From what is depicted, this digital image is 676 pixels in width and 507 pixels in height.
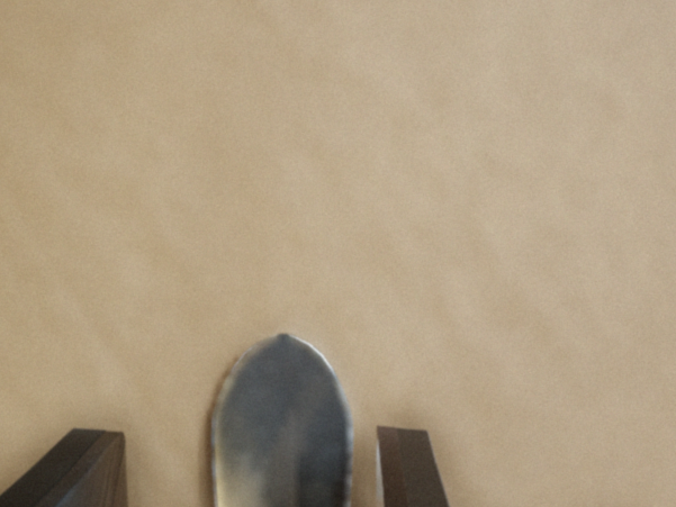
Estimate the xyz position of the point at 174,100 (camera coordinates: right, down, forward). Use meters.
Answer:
(-0.023, -0.021, 0.111)

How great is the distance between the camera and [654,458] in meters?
0.114

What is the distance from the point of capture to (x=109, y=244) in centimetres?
11.3

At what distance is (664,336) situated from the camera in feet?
0.368

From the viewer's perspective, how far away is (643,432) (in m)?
0.114

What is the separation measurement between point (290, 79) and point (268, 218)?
20mm

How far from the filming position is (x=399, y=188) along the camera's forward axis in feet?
0.365

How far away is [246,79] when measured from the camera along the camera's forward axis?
0.110 meters

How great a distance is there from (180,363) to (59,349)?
18 mm

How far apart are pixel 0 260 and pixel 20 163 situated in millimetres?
14

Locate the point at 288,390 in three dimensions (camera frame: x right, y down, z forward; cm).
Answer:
(-0.7, 2.0, 11.2)

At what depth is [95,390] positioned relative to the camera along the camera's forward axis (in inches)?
4.53

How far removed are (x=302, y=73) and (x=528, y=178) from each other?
0.035 m

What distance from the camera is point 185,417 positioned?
11.5cm

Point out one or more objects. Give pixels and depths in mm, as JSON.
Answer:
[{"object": "metal spoon", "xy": [304, 435], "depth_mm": 112}]
